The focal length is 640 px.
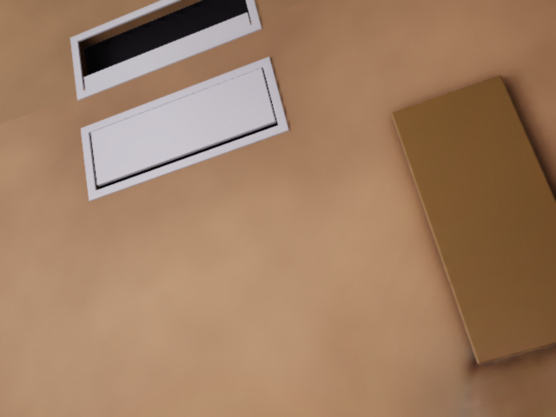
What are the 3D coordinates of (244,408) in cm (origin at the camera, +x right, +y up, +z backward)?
(-3.7, -22.1, -70.4)

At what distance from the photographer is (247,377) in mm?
714

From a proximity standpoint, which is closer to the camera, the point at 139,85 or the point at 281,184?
the point at 281,184

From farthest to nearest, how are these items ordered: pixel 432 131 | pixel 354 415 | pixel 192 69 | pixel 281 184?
1. pixel 192 69
2. pixel 281 184
3. pixel 432 131
4. pixel 354 415

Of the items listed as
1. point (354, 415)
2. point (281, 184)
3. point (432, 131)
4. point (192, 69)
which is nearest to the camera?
point (354, 415)

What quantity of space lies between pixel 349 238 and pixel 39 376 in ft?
1.38

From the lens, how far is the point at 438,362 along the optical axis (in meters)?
0.66

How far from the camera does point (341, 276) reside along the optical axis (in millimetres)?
721

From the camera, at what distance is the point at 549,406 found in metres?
0.62

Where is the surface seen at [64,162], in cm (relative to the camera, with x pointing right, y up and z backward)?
(-29.7, 6.4, -88.9)

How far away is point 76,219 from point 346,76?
40.1 cm

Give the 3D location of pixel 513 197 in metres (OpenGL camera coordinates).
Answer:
(0.251, 0.012, -0.679)

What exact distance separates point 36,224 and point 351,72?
46.7 centimetres

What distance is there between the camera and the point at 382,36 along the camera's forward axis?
2.651ft

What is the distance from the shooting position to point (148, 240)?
80.9cm

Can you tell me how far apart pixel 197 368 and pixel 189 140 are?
0.29 metres

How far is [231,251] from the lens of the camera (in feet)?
2.53

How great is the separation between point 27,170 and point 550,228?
685 millimetres

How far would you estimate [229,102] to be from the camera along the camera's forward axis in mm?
841

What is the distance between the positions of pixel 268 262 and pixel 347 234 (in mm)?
98

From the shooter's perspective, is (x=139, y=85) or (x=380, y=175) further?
(x=139, y=85)

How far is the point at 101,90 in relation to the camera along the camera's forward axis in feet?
2.99

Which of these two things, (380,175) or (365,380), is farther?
(380,175)
